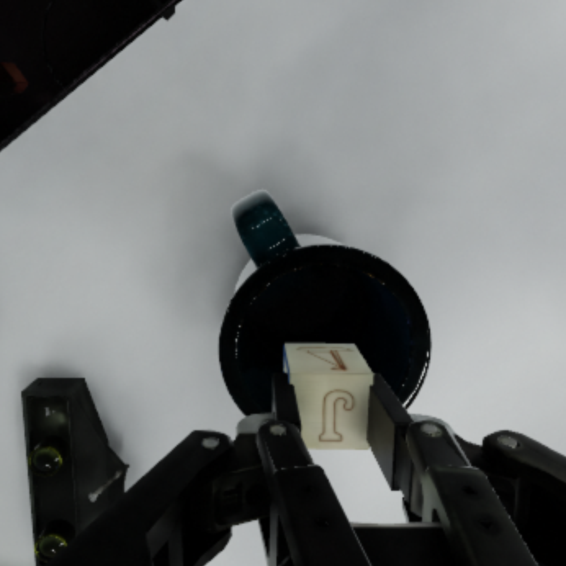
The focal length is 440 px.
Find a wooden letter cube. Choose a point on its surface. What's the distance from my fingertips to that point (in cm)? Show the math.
Where the fingertips would meet: at (324, 396), depth ~ 16.5 cm
Wooden letter cube: at (337, 378), depth ~ 15.2 cm
Forward = object depth - fingertip depth = 15.2 - 16.5 = -1.3 cm
Right of the fingertips ~ 0.2 cm
Down from the fingertips ~ -1.0 cm
Total distance = sqrt(forward**2 + right**2 + down**2) = sqrt((-1.3)**2 + 0.2**2 + (-1.0)**2) = 1.7 cm
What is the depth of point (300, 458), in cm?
10.5
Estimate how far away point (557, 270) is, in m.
0.300
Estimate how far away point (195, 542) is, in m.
0.109
